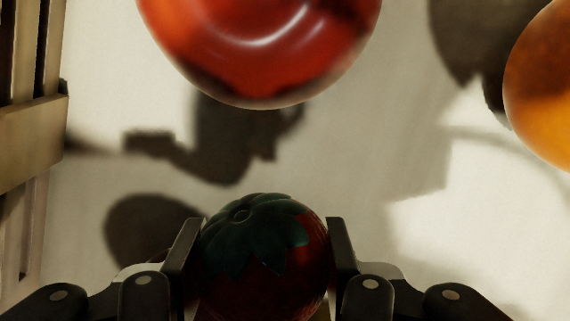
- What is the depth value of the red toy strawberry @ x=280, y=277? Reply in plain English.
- Maybe 11.6 cm.
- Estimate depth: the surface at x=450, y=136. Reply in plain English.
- Somewhere near 18.3 cm.
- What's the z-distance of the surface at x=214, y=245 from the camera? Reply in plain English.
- Looks like 12.0 cm.
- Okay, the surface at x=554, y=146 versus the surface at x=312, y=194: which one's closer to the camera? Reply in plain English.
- The surface at x=554, y=146 is in front.
